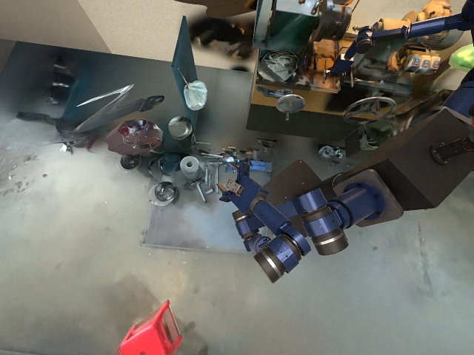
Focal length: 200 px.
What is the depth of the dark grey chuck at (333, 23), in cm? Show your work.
True size ≈ 16.3 cm
Edges: (320, 20), (348, 27)
Apparent size = √((348 − 320)² + (27 − 20)²) = 29 px
Depth = focal length × true size ÷ apparent size = 200 × 16.3 ÷ 29 = 112.4 cm
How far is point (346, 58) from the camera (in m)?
1.097
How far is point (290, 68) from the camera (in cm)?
121.6
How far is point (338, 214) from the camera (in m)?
0.549
